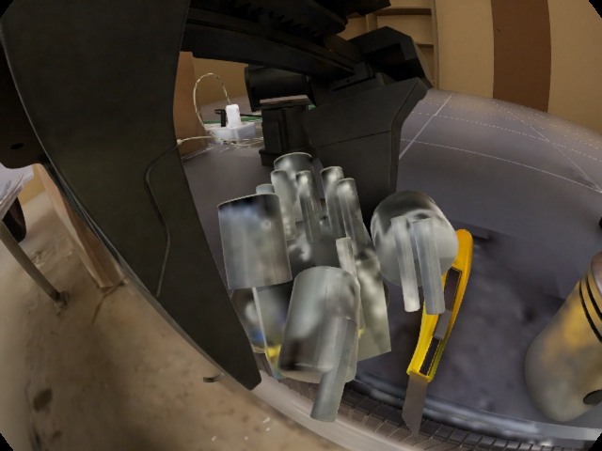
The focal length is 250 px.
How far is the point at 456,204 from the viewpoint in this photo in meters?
0.215

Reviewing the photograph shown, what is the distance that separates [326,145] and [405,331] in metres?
0.101

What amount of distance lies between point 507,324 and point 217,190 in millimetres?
307

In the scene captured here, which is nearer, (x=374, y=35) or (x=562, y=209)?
(x=374, y=35)

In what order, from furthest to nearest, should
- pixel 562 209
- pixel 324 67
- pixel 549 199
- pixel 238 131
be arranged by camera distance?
pixel 238 131 → pixel 549 199 → pixel 562 209 → pixel 324 67

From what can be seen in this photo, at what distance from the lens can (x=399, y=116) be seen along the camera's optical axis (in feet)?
0.292

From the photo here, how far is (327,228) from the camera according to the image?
3.38 inches

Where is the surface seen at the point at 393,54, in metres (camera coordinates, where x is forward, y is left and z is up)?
(0.097, -0.045, 0.083)

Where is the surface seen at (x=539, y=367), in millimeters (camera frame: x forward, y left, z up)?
(65, -111, -66)

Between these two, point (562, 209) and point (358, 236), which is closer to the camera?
point (358, 236)

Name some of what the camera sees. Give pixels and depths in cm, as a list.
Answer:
- white charger plug [232, 116]: 46.9 cm

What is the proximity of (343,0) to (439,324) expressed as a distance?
0.134m

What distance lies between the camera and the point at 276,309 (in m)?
0.073

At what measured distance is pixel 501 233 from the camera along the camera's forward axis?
0.555 ft

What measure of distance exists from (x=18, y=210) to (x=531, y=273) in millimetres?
1552

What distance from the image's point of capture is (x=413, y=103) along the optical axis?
91mm

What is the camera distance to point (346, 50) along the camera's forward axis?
86 millimetres

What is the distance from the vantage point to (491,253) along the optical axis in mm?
153
